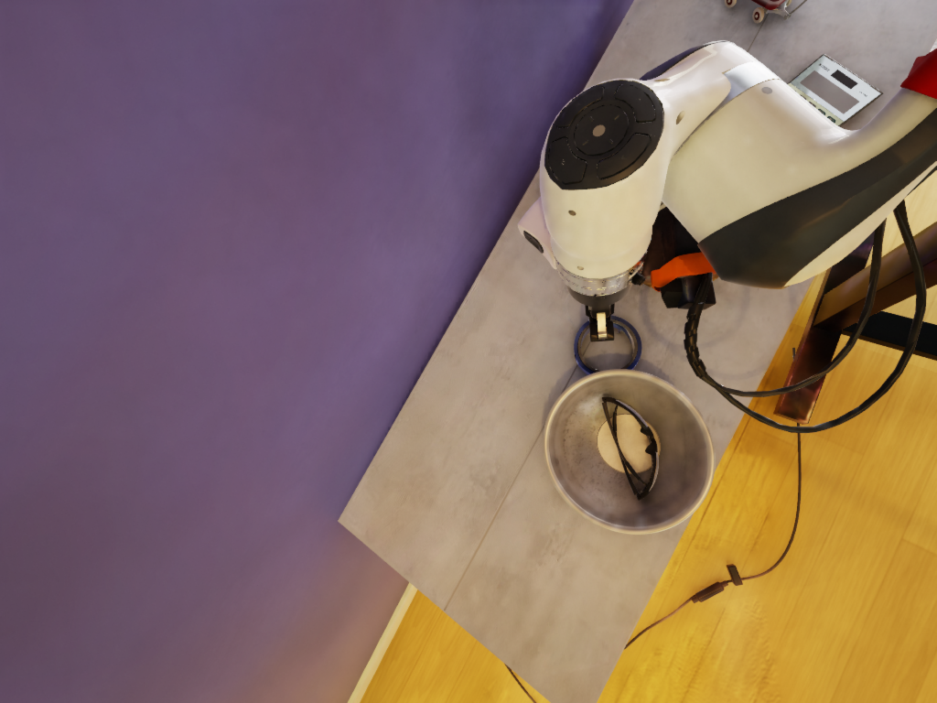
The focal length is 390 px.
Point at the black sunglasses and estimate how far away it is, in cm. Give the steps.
Position in the image: (649, 449)
Opposite edges: (621, 401), (651, 488)
Size in pixels = √((651 - 621)² + (488 - 401)²) = 92 px
Physical size ≈ 11.2 cm
Depth = focal length × physical size / size in pixels = 390 × 11.2 / 92 = 47.5 cm
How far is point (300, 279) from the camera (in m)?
0.377
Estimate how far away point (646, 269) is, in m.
0.380
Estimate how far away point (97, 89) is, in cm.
20.8
